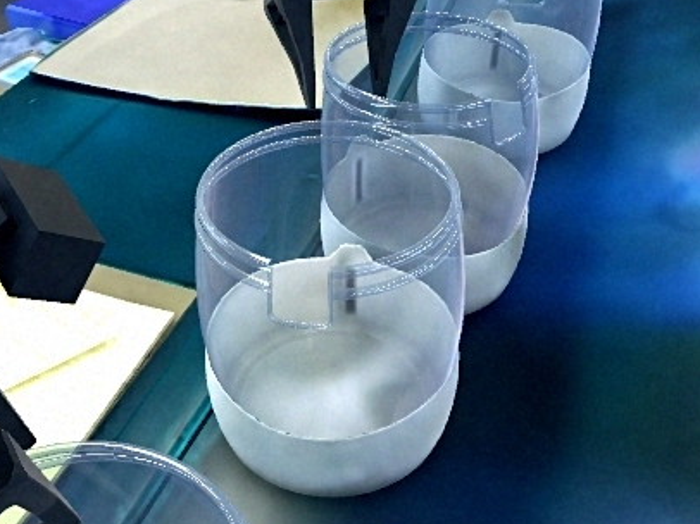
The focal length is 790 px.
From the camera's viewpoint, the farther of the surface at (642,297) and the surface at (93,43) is the surface at (93,43).
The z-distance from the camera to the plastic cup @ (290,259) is 559 millimetres.
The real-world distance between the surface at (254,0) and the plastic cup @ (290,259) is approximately 630 millimetres.
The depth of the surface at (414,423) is 463 millimetres.
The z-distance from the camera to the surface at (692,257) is 683 millimetres.
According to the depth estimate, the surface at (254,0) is 1078 millimetres from the camera.
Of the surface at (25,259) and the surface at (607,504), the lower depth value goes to the surface at (25,259).
